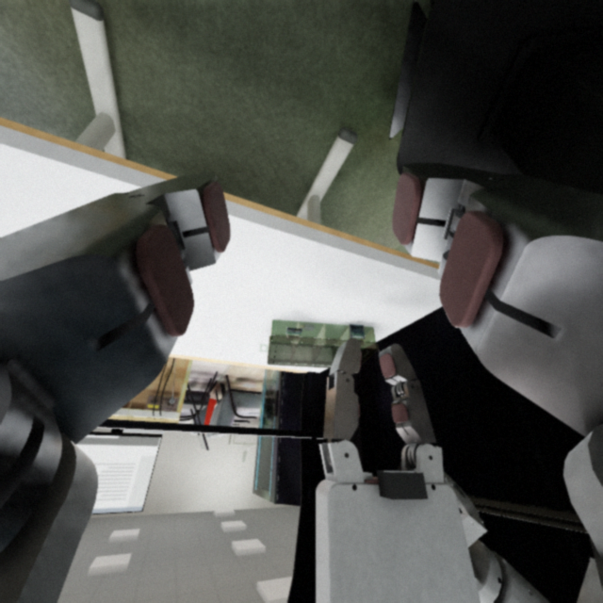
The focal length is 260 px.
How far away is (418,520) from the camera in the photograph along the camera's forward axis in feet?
0.863

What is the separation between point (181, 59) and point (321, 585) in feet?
3.500

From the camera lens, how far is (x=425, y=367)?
142.4cm

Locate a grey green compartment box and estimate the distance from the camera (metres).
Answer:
[319,344], 0.446 metres

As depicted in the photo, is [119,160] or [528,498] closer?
[119,160]

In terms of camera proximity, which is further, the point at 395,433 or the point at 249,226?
the point at 395,433

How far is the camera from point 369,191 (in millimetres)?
1016

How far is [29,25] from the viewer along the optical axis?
2.077 feet

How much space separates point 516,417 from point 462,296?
1319 millimetres

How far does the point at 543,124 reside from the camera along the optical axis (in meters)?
0.438

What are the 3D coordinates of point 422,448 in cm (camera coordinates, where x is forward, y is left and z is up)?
(30.3, -14.4, -17.5)

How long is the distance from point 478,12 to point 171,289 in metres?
0.684

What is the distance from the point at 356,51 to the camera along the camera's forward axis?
66.4 cm

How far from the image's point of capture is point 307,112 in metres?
0.785

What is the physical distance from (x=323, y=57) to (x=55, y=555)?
3.080 feet

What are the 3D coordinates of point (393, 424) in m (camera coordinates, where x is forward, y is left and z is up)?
(1.561, -0.561, -0.751)

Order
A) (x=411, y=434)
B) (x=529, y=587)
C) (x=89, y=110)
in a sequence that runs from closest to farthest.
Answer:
(x=411, y=434) → (x=529, y=587) → (x=89, y=110)

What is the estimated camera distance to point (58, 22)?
627 millimetres
